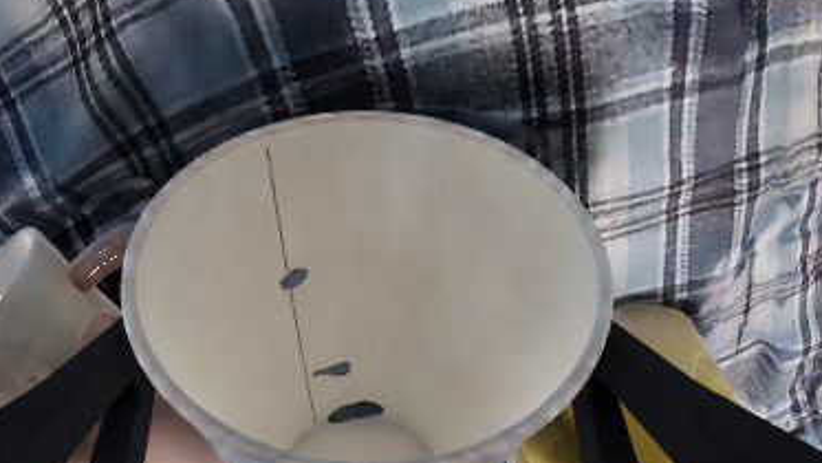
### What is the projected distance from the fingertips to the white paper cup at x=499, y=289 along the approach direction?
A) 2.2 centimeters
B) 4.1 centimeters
A)

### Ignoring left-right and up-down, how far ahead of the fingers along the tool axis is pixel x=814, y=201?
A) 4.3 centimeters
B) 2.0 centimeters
A)

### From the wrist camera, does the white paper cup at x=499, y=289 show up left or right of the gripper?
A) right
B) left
A)

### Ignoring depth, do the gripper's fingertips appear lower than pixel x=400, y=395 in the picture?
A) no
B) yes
A)

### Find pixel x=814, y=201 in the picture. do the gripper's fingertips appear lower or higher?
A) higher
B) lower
B)

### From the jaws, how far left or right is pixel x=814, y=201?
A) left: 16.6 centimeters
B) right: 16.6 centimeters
B)

